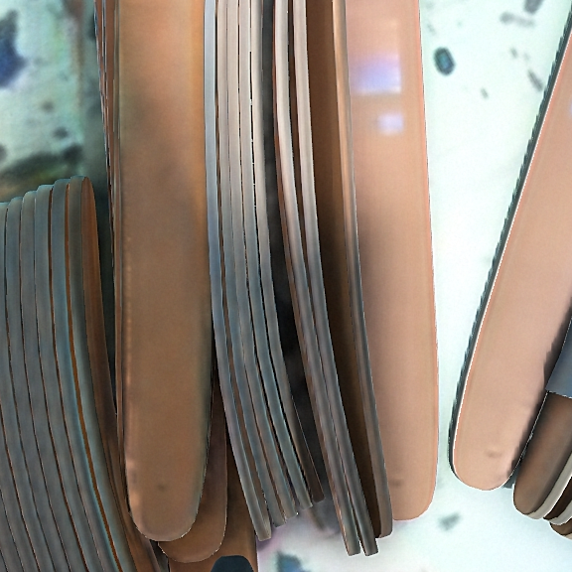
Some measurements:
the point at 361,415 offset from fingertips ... right: 29 millimeters, up: 4 millimeters, forward: 45 millimeters
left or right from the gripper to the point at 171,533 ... left
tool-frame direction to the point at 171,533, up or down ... down
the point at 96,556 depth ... 140 millimeters
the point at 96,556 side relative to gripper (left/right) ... left
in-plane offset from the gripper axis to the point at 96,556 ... left: 29 millimeters, down: 22 millimeters
